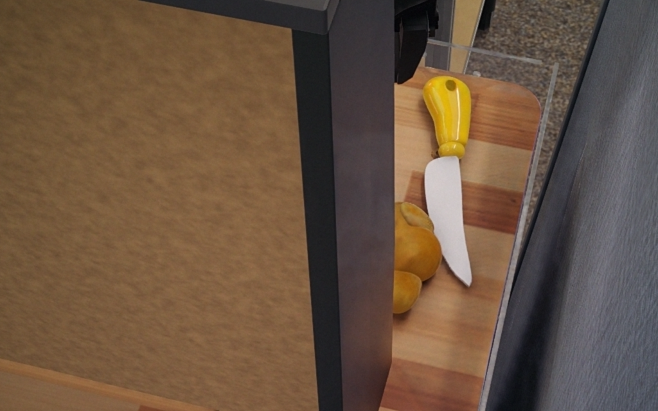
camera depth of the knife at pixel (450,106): 71 cm.
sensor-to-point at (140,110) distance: 42 cm.
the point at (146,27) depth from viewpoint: 38 cm.
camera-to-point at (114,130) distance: 43 cm.
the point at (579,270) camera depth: 63 cm.
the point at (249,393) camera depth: 59 cm.
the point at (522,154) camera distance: 70 cm.
